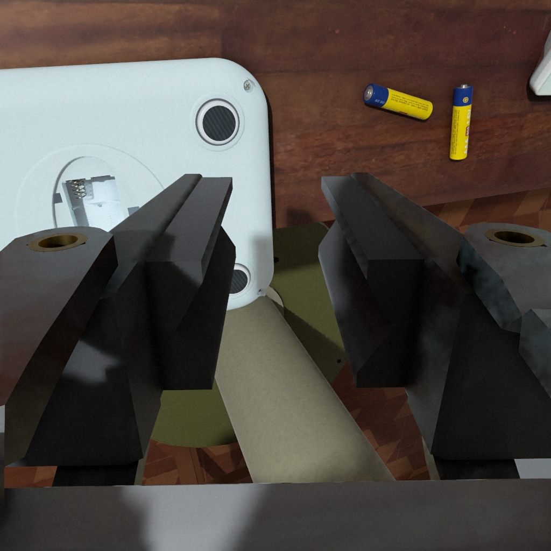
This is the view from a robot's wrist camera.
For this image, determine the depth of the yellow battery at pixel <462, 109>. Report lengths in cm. 24.9 cm.
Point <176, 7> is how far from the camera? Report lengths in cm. 18.1 cm.
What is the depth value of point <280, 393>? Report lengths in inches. 21.6 in.
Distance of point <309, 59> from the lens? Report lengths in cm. 21.2 cm.
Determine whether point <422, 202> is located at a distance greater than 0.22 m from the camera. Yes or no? Yes.
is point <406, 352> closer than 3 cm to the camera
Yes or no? No.
